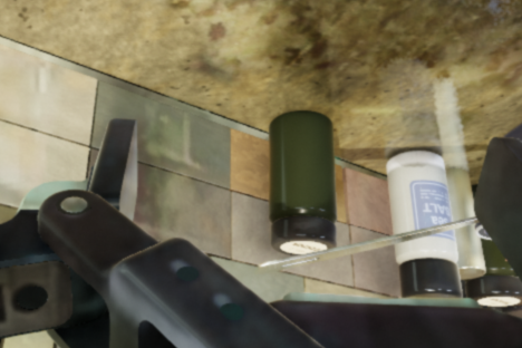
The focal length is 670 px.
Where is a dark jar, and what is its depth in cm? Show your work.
Pixel: (307, 175)
Edges: (268, 167), (335, 167)
Apparent size = 335 - 268 = 67 px
Actual size ≈ 4.4 cm
Distance = focal length * actual size / apparent size = 670 * 4.4 / 67 = 44.0 cm
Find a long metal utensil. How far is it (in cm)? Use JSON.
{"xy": [354, 247], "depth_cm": 36.6}
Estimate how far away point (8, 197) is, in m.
0.36
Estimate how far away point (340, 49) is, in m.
0.39
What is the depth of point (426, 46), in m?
0.38
